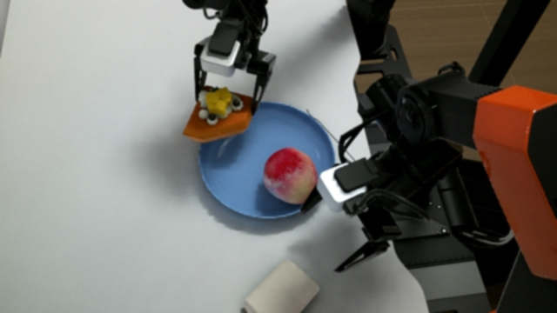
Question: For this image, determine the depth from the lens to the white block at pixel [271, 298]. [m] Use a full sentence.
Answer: The white block at pixel [271, 298] lies at roughly 0.695 m from the camera.

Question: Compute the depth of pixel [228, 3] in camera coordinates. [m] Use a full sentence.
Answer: Pixel [228, 3] sits 0.659 m from the camera.

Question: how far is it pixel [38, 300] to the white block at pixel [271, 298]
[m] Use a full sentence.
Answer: The straight-line distance between pixel [38, 300] and the white block at pixel [271, 298] is 0.299 m.

